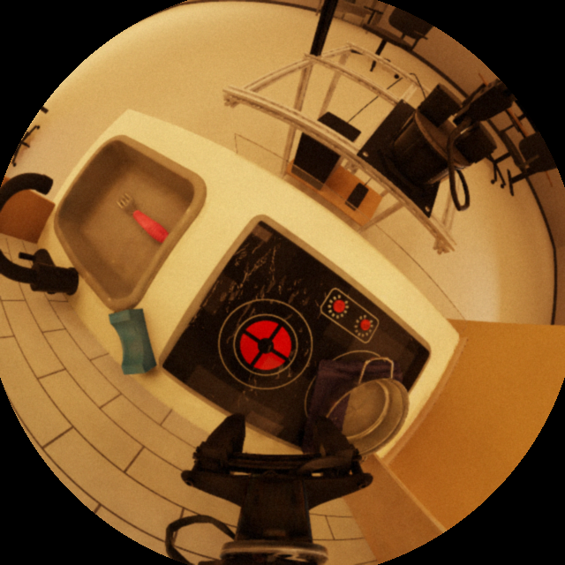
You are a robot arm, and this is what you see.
Input: Which is farther from the spot the photo was taken from, the fork located at x=158, y=233 or the point at x=437, y=146?
Output: the fork located at x=158, y=233
Input: What is the depth value of the silver metal pot located at x=368, y=406? (Unit: mm)
Output: approximately 181 mm
Input: What depth does the camera see the point at x=195, y=264 at? (Unit: mm)
Output: approximately 190 mm
Input: distance from camera to the point at x=433, y=164? (Unit: mm)
Output: approximately 174 mm
Input: Checking: how far is the point at x=116, y=298 from my camera right now? (Unit: mm)
Output: approximately 176 mm
Input: In this picture, how far from the camera is the point at x=199, y=452? (Unit: mm)
Output: approximately 86 mm
